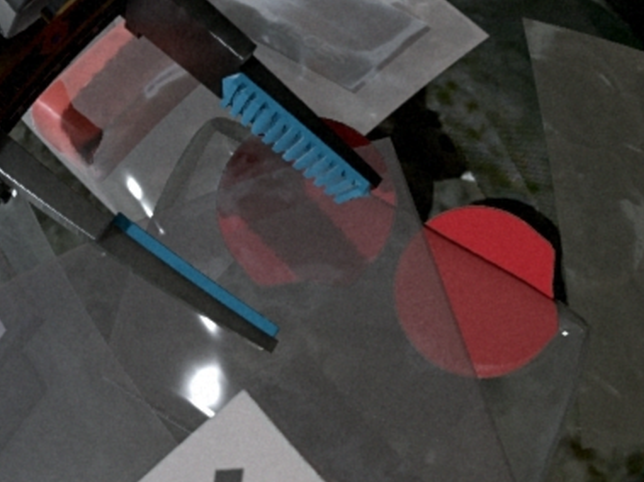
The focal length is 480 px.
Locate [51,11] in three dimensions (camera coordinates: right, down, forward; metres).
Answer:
(-0.054, -0.044, 0.077)

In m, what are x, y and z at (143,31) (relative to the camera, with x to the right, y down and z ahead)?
(-0.055, -0.062, 0.130)

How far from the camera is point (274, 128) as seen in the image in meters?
0.128

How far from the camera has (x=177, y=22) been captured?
11.7cm

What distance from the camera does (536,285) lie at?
0.165 m

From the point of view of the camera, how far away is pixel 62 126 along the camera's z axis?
0.656 feet

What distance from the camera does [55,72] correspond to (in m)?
0.120

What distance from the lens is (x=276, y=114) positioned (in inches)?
4.94

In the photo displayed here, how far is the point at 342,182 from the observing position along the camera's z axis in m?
0.132

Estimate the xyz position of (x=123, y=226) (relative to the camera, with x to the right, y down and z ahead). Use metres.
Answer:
(-0.046, -0.005, 0.107)

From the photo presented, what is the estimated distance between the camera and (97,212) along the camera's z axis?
0.100m

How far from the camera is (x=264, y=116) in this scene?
0.412 ft
